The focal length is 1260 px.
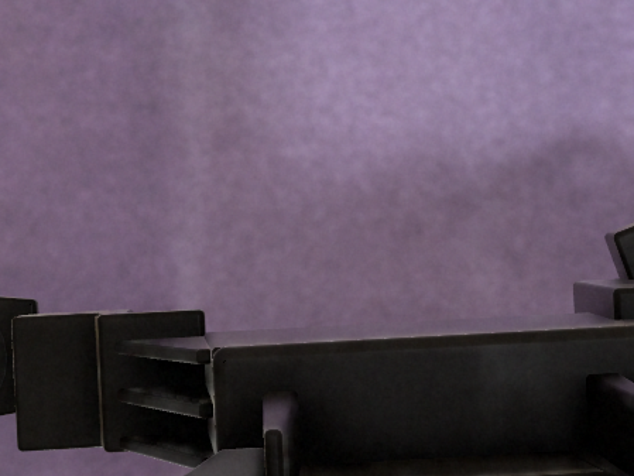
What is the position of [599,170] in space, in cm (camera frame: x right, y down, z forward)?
(4.6, -1.1, 20.4)

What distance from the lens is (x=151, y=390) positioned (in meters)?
0.13

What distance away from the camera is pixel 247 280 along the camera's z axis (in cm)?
20.8

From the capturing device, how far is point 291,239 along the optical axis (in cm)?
20.8

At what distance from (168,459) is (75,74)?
0.11 m

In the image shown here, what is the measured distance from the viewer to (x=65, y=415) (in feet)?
0.45

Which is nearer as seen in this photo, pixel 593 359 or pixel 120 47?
pixel 593 359

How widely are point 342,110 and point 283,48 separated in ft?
0.05

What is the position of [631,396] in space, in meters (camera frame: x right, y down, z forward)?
(0.025, 0.013, 0.099)

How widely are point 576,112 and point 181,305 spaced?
7.2cm

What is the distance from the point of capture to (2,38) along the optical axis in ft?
0.71

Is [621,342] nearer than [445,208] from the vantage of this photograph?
Yes

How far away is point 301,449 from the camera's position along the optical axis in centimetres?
11.4

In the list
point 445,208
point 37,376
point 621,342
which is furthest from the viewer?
point 445,208

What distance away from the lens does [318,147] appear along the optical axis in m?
0.21

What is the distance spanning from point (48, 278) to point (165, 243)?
0.02m

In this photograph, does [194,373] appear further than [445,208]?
No

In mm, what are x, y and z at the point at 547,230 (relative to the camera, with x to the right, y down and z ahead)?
(37, -1, 203)

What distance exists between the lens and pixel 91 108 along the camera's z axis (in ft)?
0.70

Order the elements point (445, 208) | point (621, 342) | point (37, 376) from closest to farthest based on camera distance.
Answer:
point (621, 342)
point (37, 376)
point (445, 208)

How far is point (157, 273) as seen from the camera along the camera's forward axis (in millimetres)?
209
